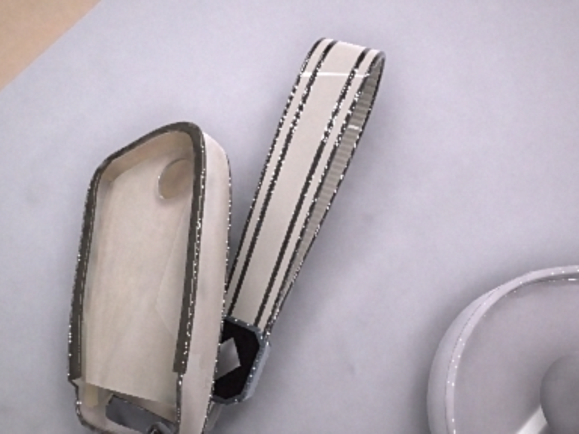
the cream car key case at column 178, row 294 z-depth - 9.5 centimeters.
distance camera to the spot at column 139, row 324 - 9.7 centimeters.
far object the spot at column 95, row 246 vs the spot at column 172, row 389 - The spot at column 95, row 246.
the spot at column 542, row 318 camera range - 10.4 centimeters.
